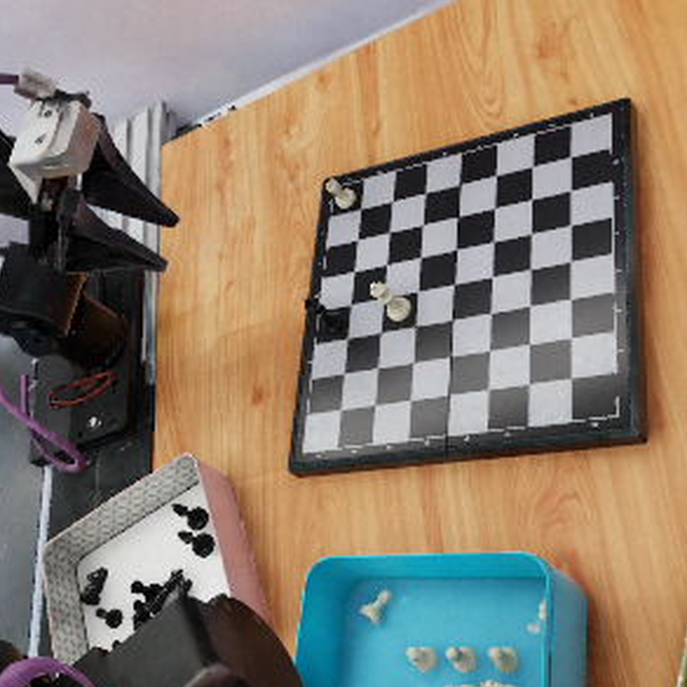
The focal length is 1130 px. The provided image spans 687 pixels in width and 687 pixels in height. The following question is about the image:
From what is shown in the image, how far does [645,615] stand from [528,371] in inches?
7.39

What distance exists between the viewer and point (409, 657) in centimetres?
78.1

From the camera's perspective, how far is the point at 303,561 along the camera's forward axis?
89.0cm

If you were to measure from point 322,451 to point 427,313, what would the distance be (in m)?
0.14

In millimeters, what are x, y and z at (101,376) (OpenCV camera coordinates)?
(-227, 30, 1056)

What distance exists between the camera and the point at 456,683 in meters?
0.78

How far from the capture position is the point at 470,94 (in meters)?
1.01

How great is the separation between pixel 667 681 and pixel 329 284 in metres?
0.42

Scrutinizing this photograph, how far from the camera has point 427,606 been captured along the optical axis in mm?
815

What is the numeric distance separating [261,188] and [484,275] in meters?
0.30

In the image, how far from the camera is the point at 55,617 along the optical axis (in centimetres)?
94.0

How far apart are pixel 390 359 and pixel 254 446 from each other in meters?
0.15

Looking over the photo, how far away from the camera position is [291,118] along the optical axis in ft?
3.67

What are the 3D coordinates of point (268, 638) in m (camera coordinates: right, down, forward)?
(-0.032, 0.125, 0.490)

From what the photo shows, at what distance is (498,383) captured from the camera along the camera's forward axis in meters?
0.84

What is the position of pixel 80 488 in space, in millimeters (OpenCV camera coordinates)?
(-244, 134, 1045)

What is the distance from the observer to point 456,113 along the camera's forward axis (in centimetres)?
100.5
